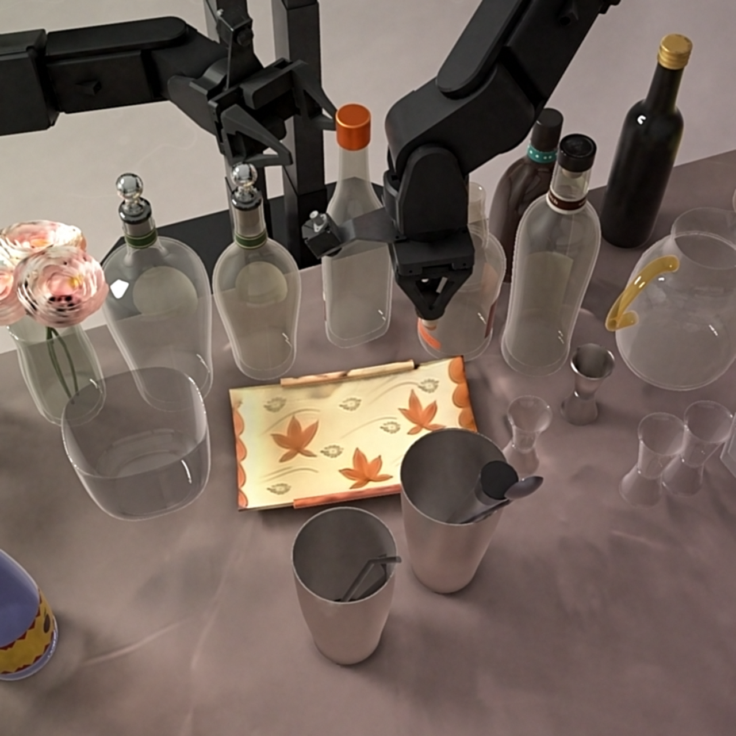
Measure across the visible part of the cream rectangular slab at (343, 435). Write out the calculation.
Real size: about 24.2 cm
Opposite edges: (237, 451), (473, 416)
Size in the image = sqrt((473 - 237)^2 + (451 - 416)^2) = 239 px
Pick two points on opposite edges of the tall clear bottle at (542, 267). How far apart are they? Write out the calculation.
Real size: about 7.5 cm
Opposite edges: (512, 262), (590, 277)
Size in the image = sqrt((590 - 512)^2 + (277 - 262)^2) = 79 px
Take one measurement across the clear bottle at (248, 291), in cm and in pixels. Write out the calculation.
Real size: about 8.5 cm
Opposite edges: (214, 297), (300, 283)
Size in the image = sqrt((300 - 214)^2 + (297 - 283)^2) = 87 px
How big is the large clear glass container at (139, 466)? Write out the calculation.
Real size: about 14.1 cm
Opposite edges: (121, 372), (157, 516)
Size in the image = sqrt((157 - 121)^2 + (516 - 372)^2) = 148 px
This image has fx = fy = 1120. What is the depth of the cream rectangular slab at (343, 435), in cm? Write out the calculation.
Distance from the camera = focal length * real size / size in the image = 1120 * 24.2 / 239 = 113.4 cm
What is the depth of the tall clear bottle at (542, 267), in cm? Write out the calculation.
Distance from the camera = focal length * real size / size in the image = 1120 * 7.5 / 79 = 106.3 cm
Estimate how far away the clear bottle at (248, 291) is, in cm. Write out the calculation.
Distance from the camera = focal length * real size / size in the image = 1120 * 8.5 / 87 = 109.4 cm
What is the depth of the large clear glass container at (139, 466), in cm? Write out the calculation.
Distance from the camera = focal length * real size / size in the image = 1120 * 14.1 / 148 = 106.7 cm
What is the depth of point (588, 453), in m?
1.142
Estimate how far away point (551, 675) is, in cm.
100.8
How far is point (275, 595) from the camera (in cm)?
105.1
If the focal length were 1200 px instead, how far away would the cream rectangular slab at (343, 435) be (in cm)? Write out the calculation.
Distance from the camera = focal length * real size / size in the image = 1200 * 24.2 / 239 = 121.5 cm
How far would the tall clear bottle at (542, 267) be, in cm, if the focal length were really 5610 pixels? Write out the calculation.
Distance from the camera = focal length * real size / size in the image = 5610 * 7.5 / 79 = 532.6 cm
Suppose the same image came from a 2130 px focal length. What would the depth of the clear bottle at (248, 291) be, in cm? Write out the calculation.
Distance from the camera = focal length * real size / size in the image = 2130 * 8.5 / 87 = 208.1 cm
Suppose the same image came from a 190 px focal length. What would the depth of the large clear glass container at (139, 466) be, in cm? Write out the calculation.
Distance from the camera = focal length * real size / size in the image = 190 * 14.1 / 148 = 18.1 cm
